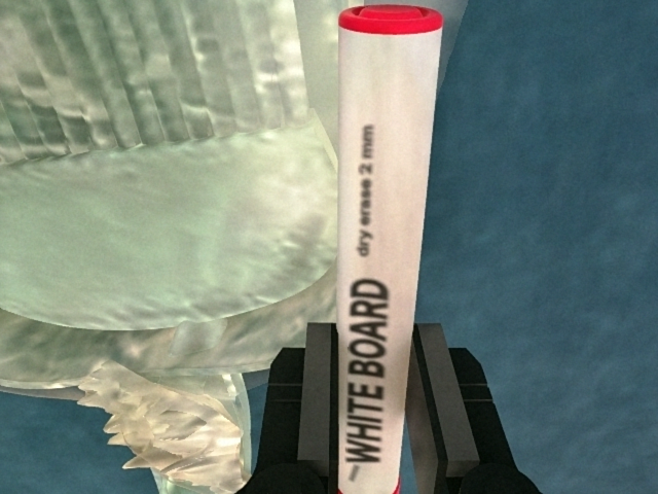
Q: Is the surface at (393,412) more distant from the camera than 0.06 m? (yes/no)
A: Yes.
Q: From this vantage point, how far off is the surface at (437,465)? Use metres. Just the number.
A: 0.092
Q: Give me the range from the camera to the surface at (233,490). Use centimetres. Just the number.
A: 18.5
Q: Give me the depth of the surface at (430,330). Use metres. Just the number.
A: 0.118
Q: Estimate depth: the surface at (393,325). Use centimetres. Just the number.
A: 11.0
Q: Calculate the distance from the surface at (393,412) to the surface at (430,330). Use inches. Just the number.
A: 0.8
